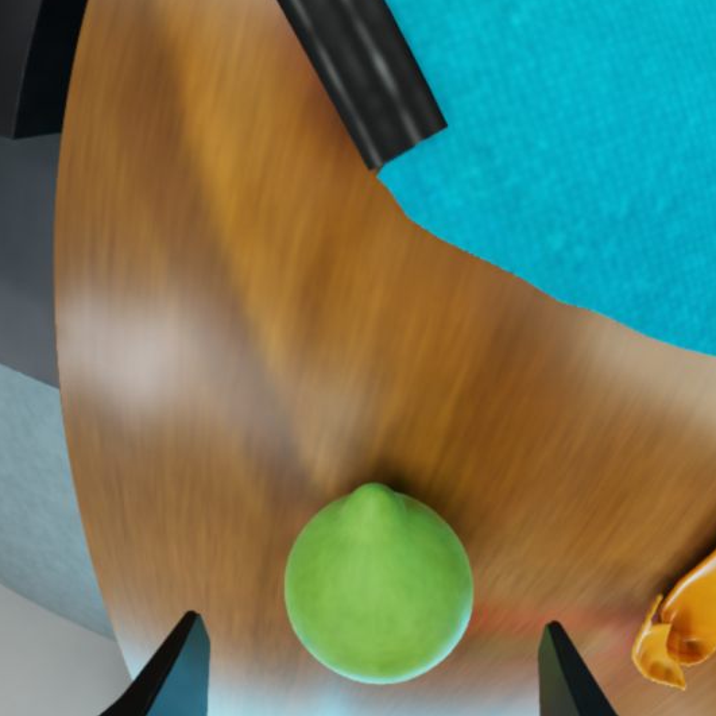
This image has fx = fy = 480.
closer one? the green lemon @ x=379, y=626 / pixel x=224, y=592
The green lemon @ x=379, y=626
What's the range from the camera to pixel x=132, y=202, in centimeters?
Roughly 10.0 centimeters
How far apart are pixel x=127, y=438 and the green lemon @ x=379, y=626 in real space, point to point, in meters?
Roughly 0.089 meters
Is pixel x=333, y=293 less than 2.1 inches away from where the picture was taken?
No
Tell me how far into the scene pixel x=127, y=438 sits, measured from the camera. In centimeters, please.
Roughly 13.2 centimeters
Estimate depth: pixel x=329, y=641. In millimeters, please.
Roughly 94 millimeters
